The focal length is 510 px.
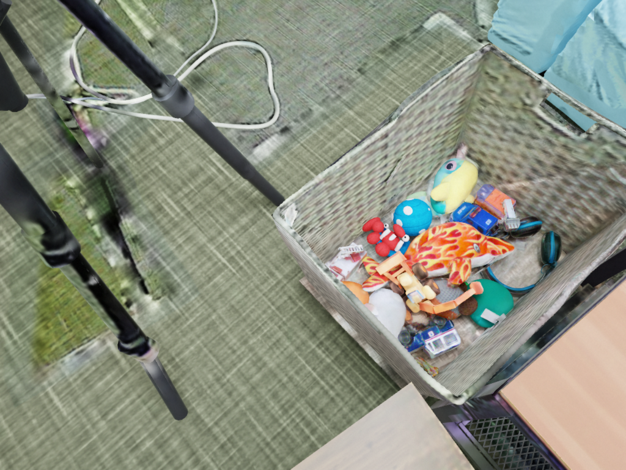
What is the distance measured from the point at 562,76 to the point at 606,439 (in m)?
0.829

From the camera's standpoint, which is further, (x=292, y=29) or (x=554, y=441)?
(x=292, y=29)

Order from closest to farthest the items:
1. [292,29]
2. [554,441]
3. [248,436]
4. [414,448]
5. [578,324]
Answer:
[414,448] < [554,441] < [578,324] < [248,436] < [292,29]

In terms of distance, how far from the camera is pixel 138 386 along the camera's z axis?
1.029 meters

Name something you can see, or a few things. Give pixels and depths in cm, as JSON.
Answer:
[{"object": "yellow plush toy", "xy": [460, 181], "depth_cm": 106.6}, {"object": "toy jeep", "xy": [434, 336], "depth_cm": 97.5}, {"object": "toy excavator", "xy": [412, 302], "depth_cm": 95.4}]

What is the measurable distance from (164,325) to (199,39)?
81.5cm

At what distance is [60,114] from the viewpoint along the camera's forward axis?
983 mm

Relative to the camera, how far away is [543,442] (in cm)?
51.8

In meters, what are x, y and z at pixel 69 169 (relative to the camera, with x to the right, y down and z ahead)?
(-0.607, -0.163, 1.268)

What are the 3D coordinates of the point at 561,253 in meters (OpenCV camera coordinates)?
(0.524, 0.038, 1.071)

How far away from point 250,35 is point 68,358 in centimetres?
94.8

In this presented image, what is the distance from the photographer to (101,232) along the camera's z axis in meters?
1.186

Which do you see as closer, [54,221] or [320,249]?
[54,221]

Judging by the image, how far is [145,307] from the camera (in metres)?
1.100

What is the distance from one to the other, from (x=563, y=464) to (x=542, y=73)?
103.5cm

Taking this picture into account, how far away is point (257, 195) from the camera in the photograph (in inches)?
47.09

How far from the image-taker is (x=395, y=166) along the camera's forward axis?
979 millimetres

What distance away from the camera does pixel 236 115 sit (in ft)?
4.266
